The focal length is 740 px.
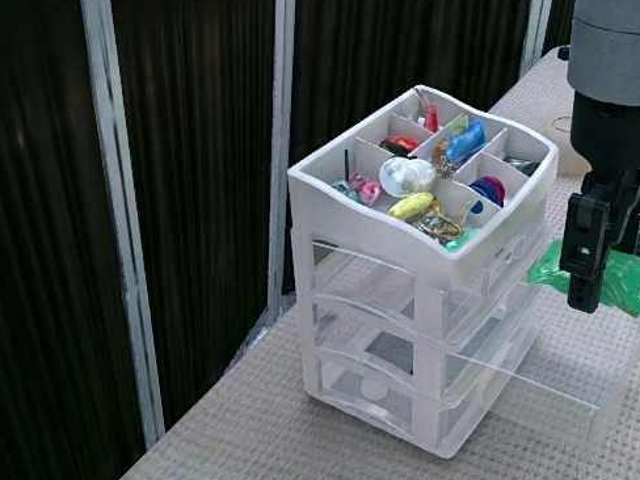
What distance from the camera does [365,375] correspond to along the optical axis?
0.647 meters

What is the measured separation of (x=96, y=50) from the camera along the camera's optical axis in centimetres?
96.4

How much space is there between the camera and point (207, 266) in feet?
4.748

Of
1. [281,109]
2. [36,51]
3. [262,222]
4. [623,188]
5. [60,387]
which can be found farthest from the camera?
[262,222]

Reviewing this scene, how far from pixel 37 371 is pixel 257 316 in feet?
2.869

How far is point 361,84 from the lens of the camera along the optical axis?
5.026 feet

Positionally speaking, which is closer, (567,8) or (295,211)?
(295,211)

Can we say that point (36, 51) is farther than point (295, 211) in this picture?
Yes

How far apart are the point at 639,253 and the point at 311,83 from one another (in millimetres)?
852

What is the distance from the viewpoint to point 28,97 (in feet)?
2.857

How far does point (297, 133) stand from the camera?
1598 millimetres

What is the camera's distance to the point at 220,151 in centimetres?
136.1

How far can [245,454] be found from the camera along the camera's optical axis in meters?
0.663

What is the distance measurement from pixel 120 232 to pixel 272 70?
0.512 m

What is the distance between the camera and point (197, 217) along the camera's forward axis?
1.348 meters

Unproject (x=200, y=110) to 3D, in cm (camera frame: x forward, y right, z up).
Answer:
(125.1, -19.8, 21.4)

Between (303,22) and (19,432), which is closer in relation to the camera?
(19,432)

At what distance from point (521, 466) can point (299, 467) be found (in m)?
0.192

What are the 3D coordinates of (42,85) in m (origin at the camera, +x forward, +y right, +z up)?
(0.890, -0.321, 0.179)

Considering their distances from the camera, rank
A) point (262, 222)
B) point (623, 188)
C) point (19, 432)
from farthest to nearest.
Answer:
point (262, 222) > point (19, 432) > point (623, 188)

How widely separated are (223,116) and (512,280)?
32.29 inches

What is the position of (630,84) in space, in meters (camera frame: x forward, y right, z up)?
(0.448, 0.192, 0.096)

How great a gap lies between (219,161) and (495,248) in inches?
34.38
